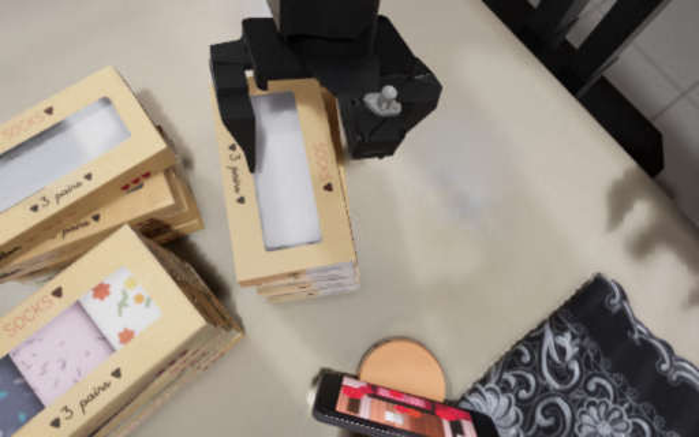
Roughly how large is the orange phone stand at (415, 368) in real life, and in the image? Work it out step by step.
Real size ~ 8.1 cm
Opposite edges: (367, 355), (444, 376)
Size in the image = sqrt((444 - 367)**2 + (376 - 355)**2) = 80 px
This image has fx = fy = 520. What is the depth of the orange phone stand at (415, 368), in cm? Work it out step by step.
Depth = focal length * real size / size in the image = 520 * 8.1 / 80 = 52.6 cm
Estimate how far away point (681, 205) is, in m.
1.438
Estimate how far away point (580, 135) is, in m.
0.618
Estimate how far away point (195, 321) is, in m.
0.366
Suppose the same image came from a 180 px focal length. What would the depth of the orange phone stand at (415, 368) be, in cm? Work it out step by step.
Depth = focal length * real size / size in the image = 180 * 8.1 / 80 = 18.2 cm
